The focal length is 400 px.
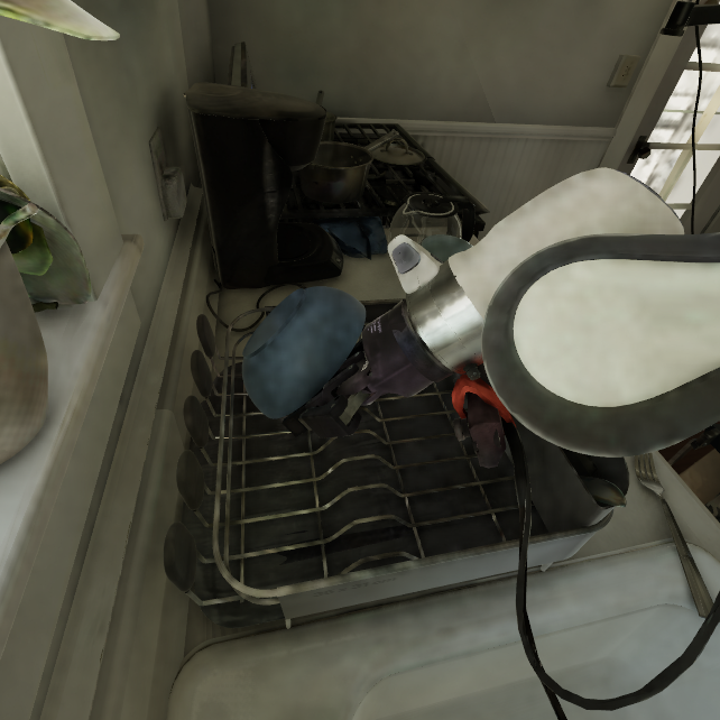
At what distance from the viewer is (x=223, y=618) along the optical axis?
383 millimetres

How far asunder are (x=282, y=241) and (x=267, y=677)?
64.0 centimetres

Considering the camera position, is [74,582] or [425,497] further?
[425,497]

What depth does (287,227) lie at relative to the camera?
32.06 inches

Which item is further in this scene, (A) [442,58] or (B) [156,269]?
(A) [442,58]

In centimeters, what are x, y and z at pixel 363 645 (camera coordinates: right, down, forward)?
(0.0, 23.3, 40.0)

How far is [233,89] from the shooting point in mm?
570

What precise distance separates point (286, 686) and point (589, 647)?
1.097 ft

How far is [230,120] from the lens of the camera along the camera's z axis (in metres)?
0.51

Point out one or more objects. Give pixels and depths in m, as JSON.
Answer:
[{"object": "black coffee maker", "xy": [274, 138], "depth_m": 0.552}, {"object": "blue bowl", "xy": [321, 335], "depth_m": 0.398}, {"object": "black stove grate", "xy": [363, 211], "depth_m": 0.906}]

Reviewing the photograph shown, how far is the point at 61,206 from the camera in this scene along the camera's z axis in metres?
0.24

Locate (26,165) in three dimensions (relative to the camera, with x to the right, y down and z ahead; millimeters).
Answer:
(-198, -118, 213)

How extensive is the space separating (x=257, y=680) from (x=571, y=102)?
2105 mm

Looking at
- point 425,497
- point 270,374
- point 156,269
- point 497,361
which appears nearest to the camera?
point 497,361

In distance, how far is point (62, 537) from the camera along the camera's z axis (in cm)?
26.0

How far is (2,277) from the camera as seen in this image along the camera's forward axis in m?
0.16

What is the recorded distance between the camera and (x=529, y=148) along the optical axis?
1.72m

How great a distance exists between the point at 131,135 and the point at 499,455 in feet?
1.62
